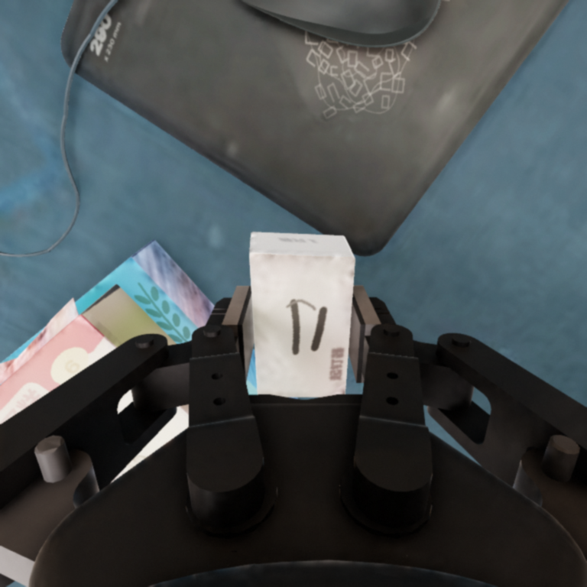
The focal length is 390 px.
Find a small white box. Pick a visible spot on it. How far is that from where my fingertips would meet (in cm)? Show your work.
Where the fingertips would meet: at (300, 313), depth: about 15.6 cm
Small white box: at (313, 326), depth: about 14.3 cm
Forward = object depth - fingertip depth = 14.3 - 15.6 = -1.3 cm
Right of the fingertips: about 0.5 cm
Down from the fingertips: about 0.4 cm
Total distance = sqrt(forward^2 + right^2 + down^2) = sqrt((-1.3)^2 + 0.5^2 + 0.4^2) = 1.4 cm
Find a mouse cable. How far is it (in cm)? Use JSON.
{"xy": [72, 181], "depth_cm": 25.0}
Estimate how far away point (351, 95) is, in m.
0.232
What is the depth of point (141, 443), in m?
0.105
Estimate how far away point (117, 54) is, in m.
0.224
